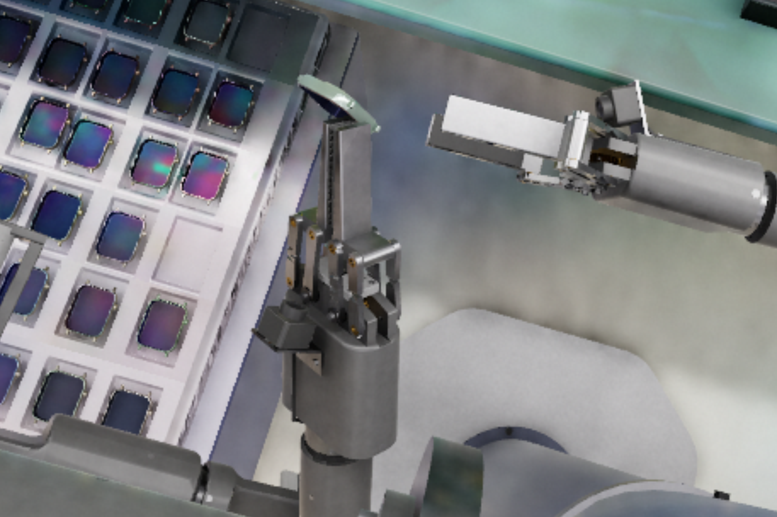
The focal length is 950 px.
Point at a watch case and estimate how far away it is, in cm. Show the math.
Position in the image: (313, 89)
Edges: (298, 76), (378, 130)
Size in the image = √((378 - 298)² + (130 - 76)²) = 97 px
Physical size ≈ 5.7 cm
Distance = focal length · physical size / size in the image = 950 · 5.7 / 97 = 55.8 cm
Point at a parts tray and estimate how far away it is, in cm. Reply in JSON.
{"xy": [260, 43], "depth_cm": 100.1}
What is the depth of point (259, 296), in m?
0.976
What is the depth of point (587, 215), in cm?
144.3
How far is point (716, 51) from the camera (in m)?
0.701
